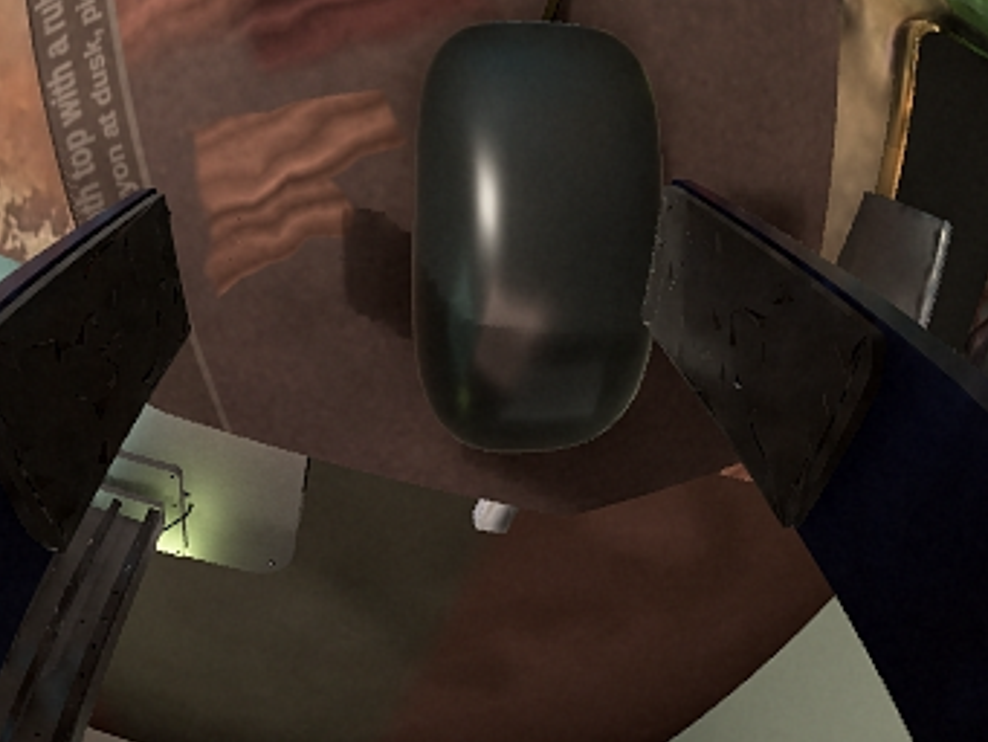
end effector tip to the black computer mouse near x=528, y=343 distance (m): 0.04
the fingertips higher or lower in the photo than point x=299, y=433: higher
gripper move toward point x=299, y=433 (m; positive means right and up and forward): [-0.04, -0.07, 0.05]
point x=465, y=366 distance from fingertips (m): 0.04
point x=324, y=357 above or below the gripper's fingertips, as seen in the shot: below
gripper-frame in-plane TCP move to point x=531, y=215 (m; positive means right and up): [0.02, 0.00]
